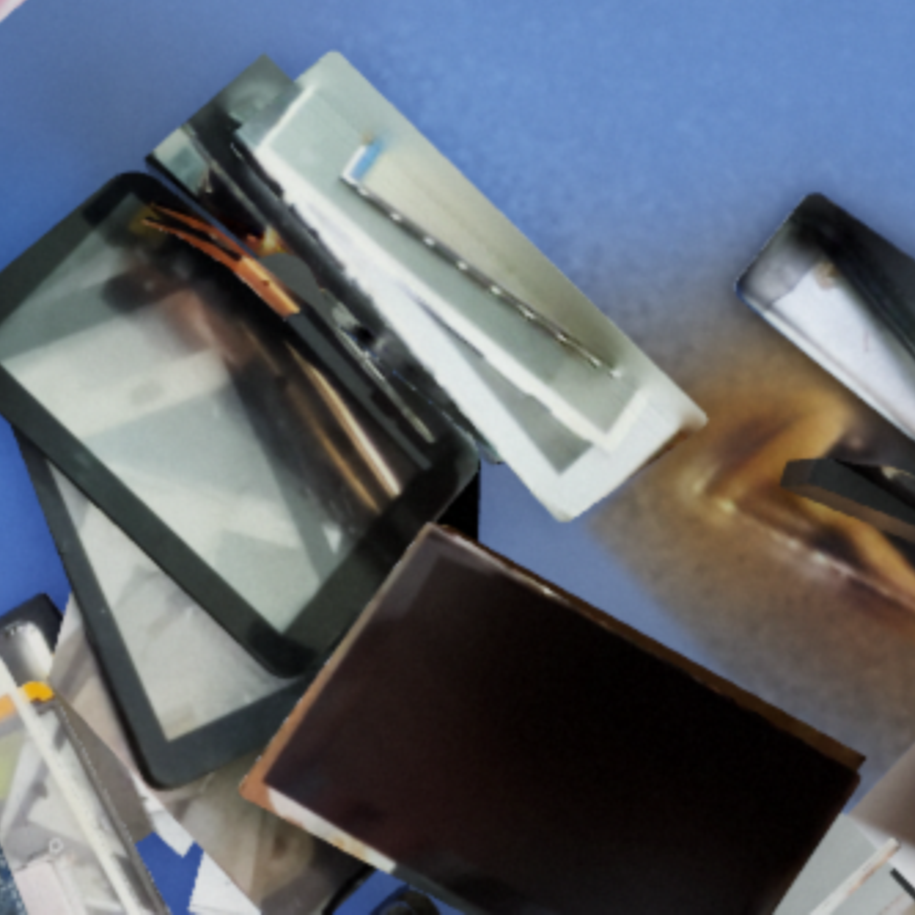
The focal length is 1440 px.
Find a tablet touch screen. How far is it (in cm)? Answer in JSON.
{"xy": [130, 388], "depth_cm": 56.8}
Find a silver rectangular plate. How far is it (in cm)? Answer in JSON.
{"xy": [910, 355], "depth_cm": 61.8}
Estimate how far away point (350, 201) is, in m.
0.582
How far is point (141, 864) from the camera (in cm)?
55.2
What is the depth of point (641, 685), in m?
0.502
